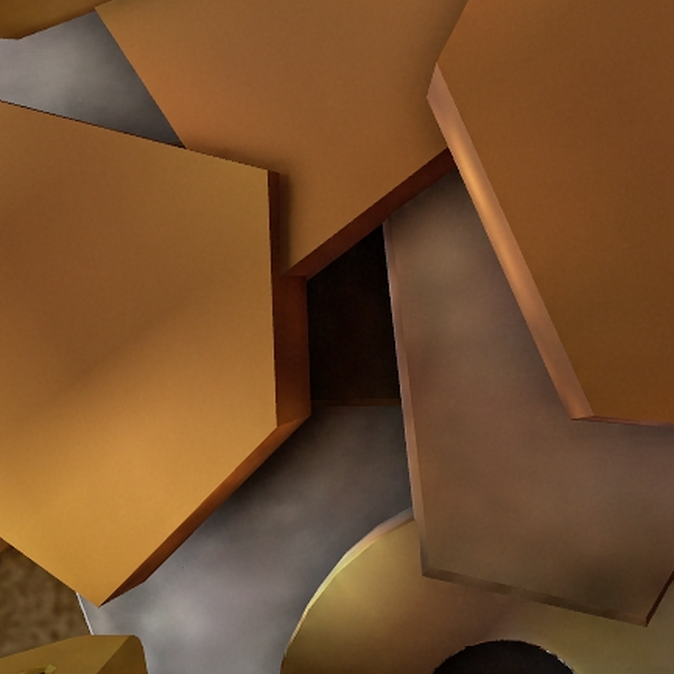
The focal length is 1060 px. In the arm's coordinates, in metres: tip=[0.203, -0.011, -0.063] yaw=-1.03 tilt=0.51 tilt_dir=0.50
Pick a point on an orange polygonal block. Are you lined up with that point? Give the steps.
Orange polygonal block: pixel (112, 301)
Spot straight below the gripper: (483, 618)
Offset right in the image ≈ -0.036 m
Offset up in the image ≈ 0.033 m
Image right, in the arm's axes = (cos(yaw), sin(yaw)) = (cos(-1.03), sin(-1.03)) = (0.515, -0.857)
Image up, in the arm's axes = (-sin(yaw), cos(yaw)) = (0.857, 0.515)
Move = offset right × image right + offset up × image up = -0.036 × (0.515, -0.857) + 0.033 × (0.857, 0.515) = (0.010, 0.048) m
Target = tip + move = (0.203, -0.011) + (0.010, 0.048) = (0.213, 0.037) m
Length of the move = √(0.010² + 0.048²) = 0.049 m
Lined up (within 0.02 m)? 0.049 ≥ 0.02, so no
